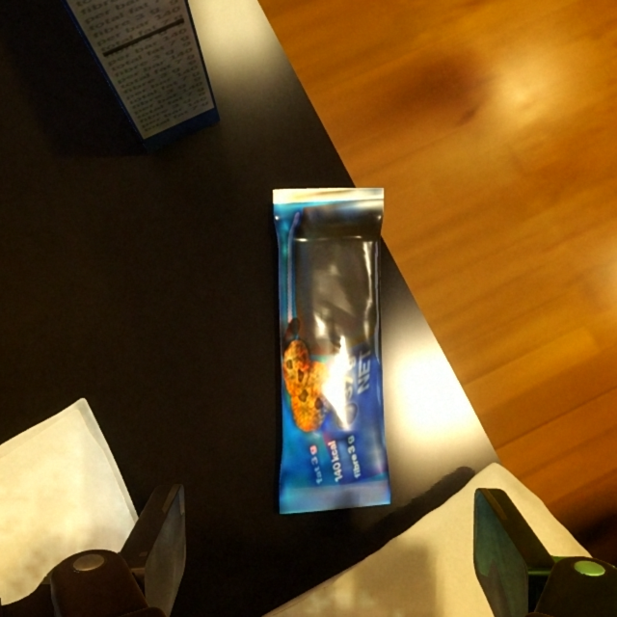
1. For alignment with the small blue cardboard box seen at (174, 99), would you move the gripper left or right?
Left.
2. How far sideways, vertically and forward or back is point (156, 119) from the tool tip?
7.0 cm left, 11.7 cm up, 13.1 cm forward.
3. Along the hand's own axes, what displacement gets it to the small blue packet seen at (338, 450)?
0.7 cm right, 1.8 cm down, 9.5 cm forward.
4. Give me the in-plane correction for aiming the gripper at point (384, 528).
2.7 cm right, 5.5 cm down.
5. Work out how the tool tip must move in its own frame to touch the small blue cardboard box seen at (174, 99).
6.1 cm left, 12.4 cm up, 12.5 cm forward.
